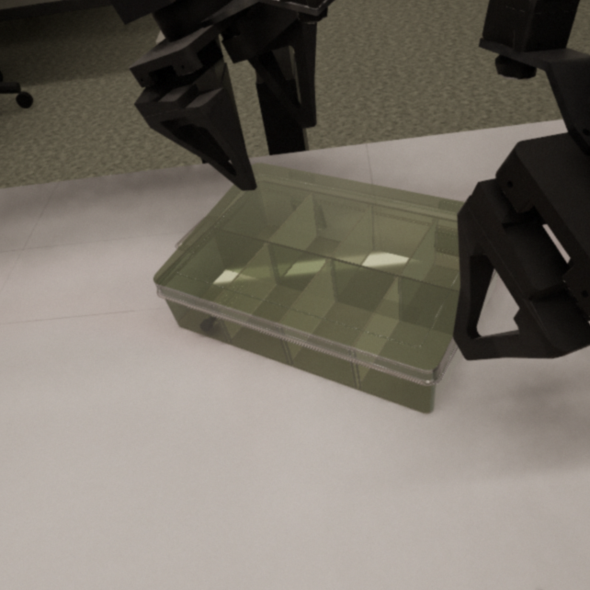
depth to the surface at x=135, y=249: 19.1 in
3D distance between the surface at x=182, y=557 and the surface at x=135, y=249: 10.7 in
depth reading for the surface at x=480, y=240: 8.3 in
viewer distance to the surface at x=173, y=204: 20.8 in
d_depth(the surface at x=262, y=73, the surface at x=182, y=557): 6.4 in
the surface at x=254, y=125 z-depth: 78.1 in
